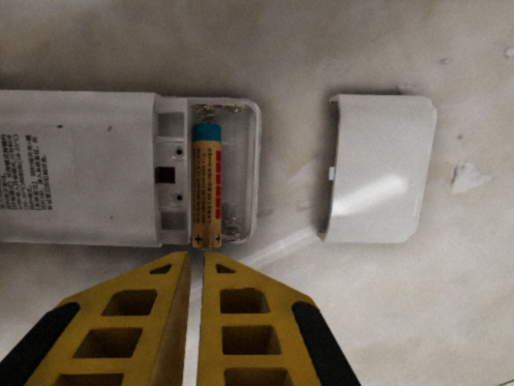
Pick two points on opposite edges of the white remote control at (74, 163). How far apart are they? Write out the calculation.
True size ~ 5.3 cm
Edge pixels: (73, 244), (76, 91)
Size in pixels = sqrt((76 - 73)**2 + (244 - 91)**2) = 153 px
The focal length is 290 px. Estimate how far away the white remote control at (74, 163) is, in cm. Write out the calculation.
Depth = focal length * true size / size in pixels = 290 * 5.3 / 153 = 10.0 cm
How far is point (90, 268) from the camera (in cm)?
12.5
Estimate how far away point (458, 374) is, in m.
0.133
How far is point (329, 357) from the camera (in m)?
0.048
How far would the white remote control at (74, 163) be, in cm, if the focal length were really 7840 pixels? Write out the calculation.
Depth = focal length * true size / size in pixels = 7840 * 5.3 / 153 = 271.6 cm
